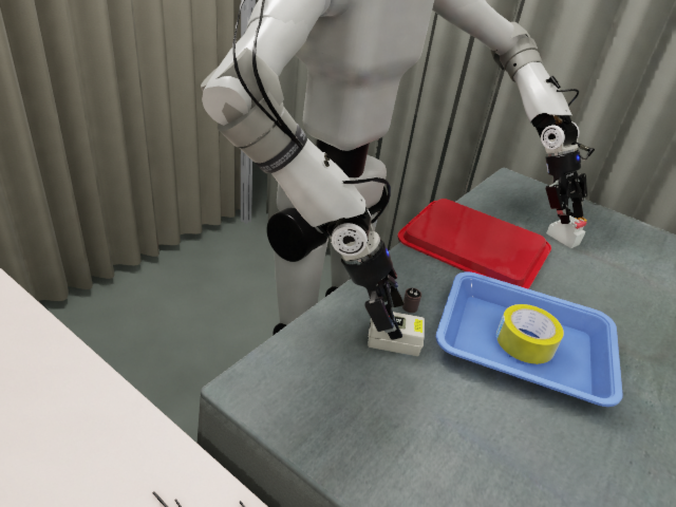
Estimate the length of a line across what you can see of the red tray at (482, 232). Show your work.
Real size ≈ 31.6 cm
Edges: (413, 218), (540, 267)
Size in pixels = sqrt((540 - 413)^2 + (267 - 218)^2) = 136 px
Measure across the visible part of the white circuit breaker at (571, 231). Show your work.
Real size ≈ 7.6 cm
Edges: (554, 222), (582, 237)
Size in pixels = sqrt((582 - 554)^2 + (237 - 222)^2) = 32 px
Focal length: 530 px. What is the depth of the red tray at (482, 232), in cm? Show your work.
Depth = focal length * real size / size in pixels = 530 * 31.6 / 136 = 123.1 cm
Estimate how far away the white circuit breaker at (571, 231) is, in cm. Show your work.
Depth = focal length * real size / size in pixels = 530 * 7.6 / 32 = 125.9 cm
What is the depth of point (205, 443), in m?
0.900
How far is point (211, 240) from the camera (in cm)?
245.4
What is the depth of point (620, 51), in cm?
135.7
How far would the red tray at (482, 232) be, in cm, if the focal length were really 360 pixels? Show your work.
Depth = focal length * real size / size in pixels = 360 * 31.6 / 136 = 83.6 cm
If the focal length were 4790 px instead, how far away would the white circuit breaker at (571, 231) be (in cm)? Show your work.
Depth = focal length * real size / size in pixels = 4790 * 7.6 / 32 = 1137.6 cm
